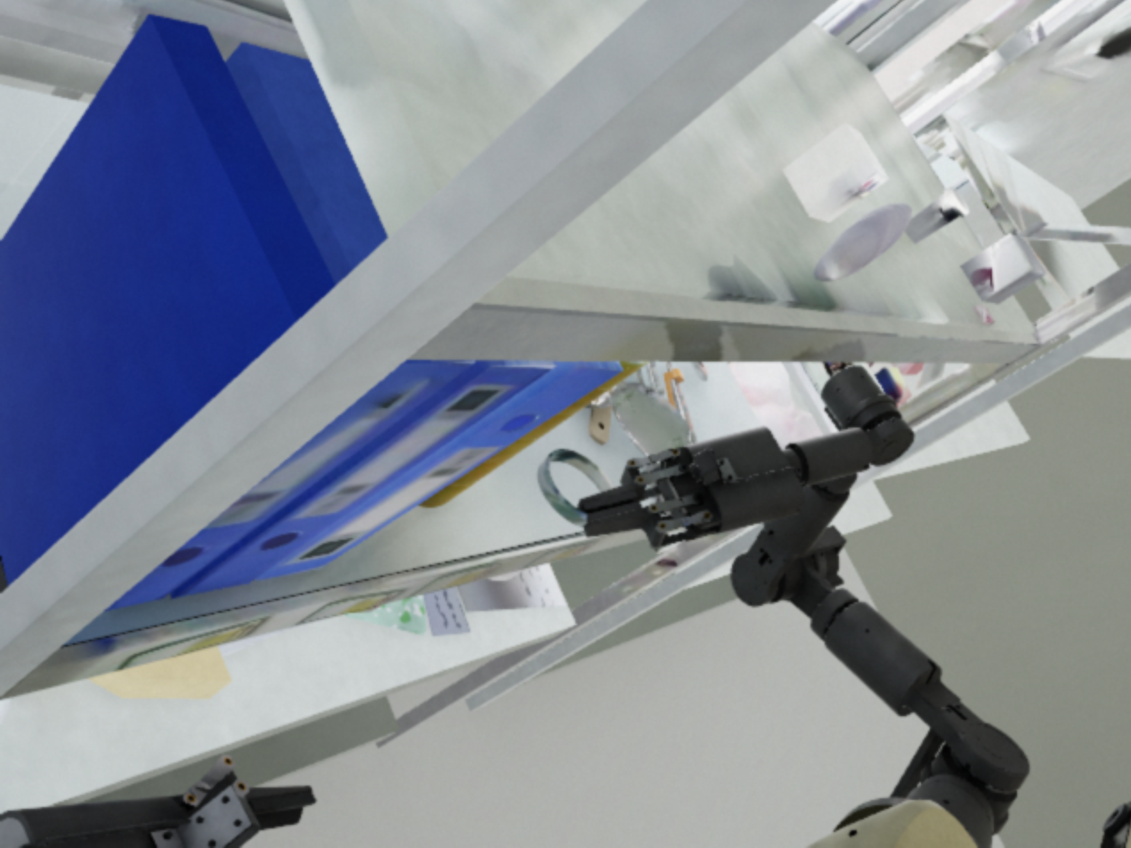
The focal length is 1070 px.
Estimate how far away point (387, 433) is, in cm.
67.3
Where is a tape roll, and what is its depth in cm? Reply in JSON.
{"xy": [554, 497], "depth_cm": 98.6}
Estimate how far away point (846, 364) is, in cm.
211.0
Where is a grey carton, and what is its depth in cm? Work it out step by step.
Pixel: (1003, 282)
Endpoints: (974, 288), (1032, 251)
Size in pixels = √((1032 − 974)² + (288 − 251)²) = 69 px
Real size ≈ 8.3 cm
Depth = focal length × real size ÷ size in pixels = 1070 × 8.3 ÷ 69 = 128.7 cm
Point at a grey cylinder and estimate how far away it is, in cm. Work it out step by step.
Pixel: (943, 211)
Endpoints: (912, 240), (961, 196)
Size in pixels = √((961 − 912)² + (240 − 196)²) = 66 px
Real size ≈ 6.9 cm
Depth = focal length × real size ÷ size in pixels = 1070 × 6.9 ÷ 66 = 111.9 cm
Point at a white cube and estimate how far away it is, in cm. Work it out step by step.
Pixel: (852, 161)
Endpoints: (799, 199), (870, 148)
Size in pixels = √((870 − 799)² + (199 − 148)²) = 87 px
Real size ≈ 7.5 cm
Depth = focal length × real size ÷ size in pixels = 1070 × 7.5 ÷ 87 = 92.2 cm
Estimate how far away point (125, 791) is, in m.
1.584
